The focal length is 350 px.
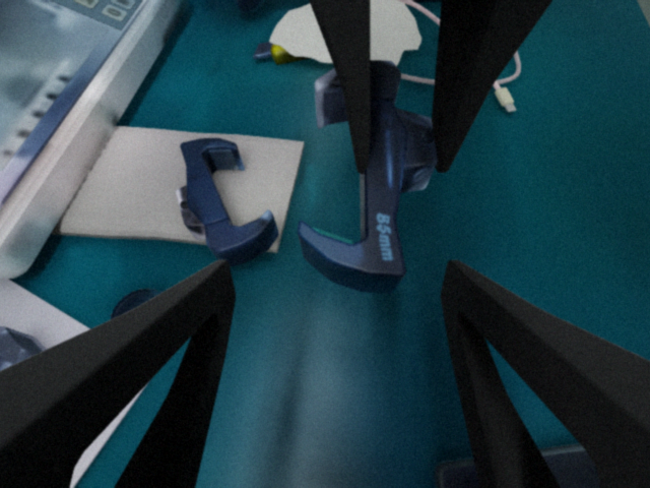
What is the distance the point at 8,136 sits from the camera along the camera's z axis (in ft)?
0.718

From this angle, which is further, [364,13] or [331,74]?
[331,74]

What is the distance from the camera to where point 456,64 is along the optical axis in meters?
0.120

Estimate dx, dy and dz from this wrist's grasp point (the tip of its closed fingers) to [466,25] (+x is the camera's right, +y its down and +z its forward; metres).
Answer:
(0.044, -0.084, 0.016)

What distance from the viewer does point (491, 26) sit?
8.6 cm

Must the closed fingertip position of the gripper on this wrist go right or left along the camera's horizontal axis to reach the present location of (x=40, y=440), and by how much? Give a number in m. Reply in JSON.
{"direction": "left", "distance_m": 0.036}

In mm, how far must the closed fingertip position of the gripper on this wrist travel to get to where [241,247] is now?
108

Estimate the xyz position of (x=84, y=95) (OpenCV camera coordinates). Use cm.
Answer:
(-16.2, -10.1, 24.7)

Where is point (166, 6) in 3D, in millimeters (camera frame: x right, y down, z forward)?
(-137, -205, 312)

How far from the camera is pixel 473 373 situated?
3.25 inches

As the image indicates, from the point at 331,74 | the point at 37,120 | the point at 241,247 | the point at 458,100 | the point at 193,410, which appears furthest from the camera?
the point at 37,120

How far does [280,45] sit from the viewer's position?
303 mm

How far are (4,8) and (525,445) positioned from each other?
15.05 inches

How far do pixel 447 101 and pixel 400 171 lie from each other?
3.0cm

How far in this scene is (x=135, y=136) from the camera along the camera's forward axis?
10.55 inches

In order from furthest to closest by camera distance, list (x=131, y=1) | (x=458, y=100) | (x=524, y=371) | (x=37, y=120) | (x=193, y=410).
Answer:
(x=131, y=1)
(x=37, y=120)
(x=458, y=100)
(x=193, y=410)
(x=524, y=371)

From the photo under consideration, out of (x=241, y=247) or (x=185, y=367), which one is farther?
(x=241, y=247)

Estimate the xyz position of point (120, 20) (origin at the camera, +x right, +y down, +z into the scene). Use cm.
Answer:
(-15.6, -17.1, 27.8)

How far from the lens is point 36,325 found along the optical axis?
20.8 centimetres

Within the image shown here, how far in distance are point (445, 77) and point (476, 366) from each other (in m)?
0.095

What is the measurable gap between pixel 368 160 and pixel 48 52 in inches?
10.32

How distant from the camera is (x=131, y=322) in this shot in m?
0.062

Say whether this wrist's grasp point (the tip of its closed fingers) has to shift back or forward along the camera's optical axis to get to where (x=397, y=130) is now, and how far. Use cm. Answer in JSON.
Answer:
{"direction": "forward", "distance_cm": 2.7}

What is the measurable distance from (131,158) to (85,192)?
1.48 inches

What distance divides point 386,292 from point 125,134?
244 millimetres

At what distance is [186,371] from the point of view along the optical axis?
0.086m
